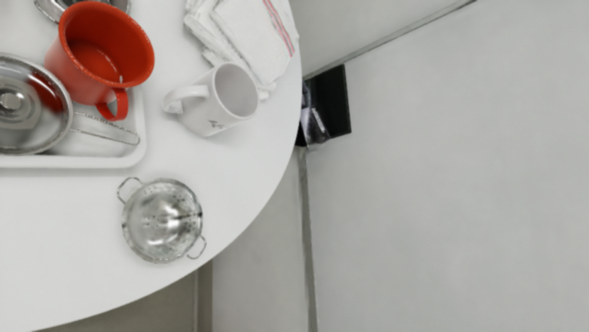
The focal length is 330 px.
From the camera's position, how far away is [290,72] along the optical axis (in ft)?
2.324

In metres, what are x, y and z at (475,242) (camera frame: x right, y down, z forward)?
(0.357, 0.150, 0.641)

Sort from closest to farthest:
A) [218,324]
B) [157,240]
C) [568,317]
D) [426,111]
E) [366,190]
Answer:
[157,240]
[568,317]
[426,111]
[366,190]
[218,324]

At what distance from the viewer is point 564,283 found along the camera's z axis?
1.795 feet

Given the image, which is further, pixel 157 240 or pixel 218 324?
pixel 218 324

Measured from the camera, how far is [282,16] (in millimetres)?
600

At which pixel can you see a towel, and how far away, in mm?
(269, 50), 555 mm

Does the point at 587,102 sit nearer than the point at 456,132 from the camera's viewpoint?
Yes

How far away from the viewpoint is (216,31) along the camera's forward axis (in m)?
0.497

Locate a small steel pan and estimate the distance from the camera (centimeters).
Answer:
(56,82), 33.7 centimeters

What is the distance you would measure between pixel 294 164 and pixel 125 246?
25.48 inches

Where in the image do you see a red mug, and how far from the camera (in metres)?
[92, 75], 0.313 metres

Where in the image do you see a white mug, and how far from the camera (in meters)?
(222, 107), 0.418 meters

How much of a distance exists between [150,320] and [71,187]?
35.39 inches

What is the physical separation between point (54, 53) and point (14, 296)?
0.774 ft

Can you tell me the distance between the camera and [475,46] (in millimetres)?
692

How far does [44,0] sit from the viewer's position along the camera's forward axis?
1.142 feet

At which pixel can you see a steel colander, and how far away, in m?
(173,236), 0.419 m

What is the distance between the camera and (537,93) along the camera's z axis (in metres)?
0.609

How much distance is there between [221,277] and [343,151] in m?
0.644

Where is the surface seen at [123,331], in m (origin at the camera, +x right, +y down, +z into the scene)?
(-0.530, 0.513, 1.010)

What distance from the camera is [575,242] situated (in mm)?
546
